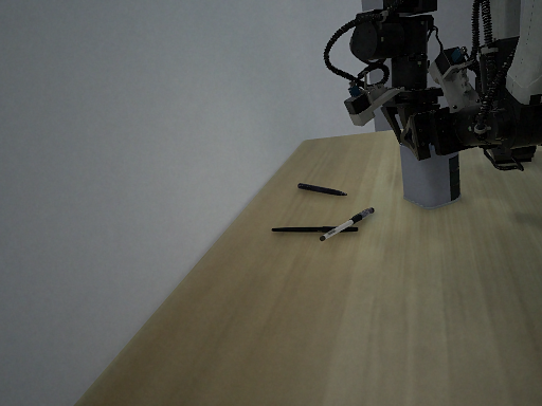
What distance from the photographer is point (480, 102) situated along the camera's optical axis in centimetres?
63.3

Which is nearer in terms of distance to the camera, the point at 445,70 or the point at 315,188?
the point at 445,70

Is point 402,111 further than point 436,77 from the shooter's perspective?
Yes

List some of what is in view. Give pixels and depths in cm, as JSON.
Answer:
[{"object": "white pen", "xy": [333, 231], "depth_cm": 66.7}, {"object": "black pen", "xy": [300, 229], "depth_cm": 72.9}, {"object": "dark blue pen", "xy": [317, 190], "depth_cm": 89.2}]

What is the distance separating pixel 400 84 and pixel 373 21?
0.117 m

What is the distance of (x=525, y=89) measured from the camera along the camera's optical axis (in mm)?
442

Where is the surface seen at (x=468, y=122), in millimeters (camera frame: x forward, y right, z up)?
(593, 268, 110)

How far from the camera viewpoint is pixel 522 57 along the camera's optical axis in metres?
0.445

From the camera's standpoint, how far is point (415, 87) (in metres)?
0.707

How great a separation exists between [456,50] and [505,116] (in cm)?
17.8

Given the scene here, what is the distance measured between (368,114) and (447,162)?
0.481ft

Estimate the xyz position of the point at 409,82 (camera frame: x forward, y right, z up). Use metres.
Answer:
(0.706, 0.223, 0.194)

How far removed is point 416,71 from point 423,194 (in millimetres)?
198

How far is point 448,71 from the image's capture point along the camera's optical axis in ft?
2.041

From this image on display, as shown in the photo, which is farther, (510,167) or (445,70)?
(445,70)

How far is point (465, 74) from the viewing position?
61.7 centimetres

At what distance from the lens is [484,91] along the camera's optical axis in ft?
1.822

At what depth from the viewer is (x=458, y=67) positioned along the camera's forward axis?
612 millimetres
